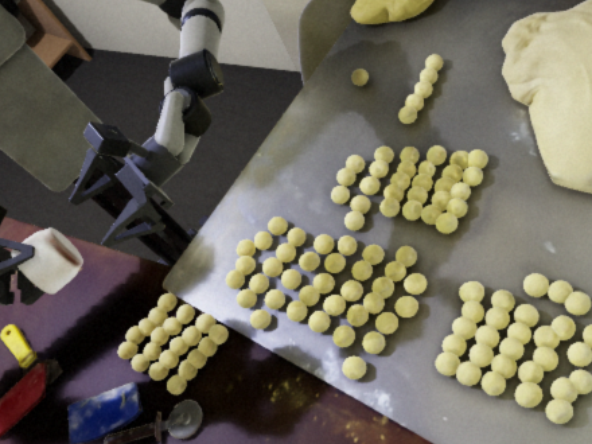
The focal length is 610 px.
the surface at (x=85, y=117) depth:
1.214 m
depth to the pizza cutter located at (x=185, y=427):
0.933 m
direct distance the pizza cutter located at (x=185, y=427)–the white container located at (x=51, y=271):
0.325 m
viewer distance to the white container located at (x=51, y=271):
0.785 m
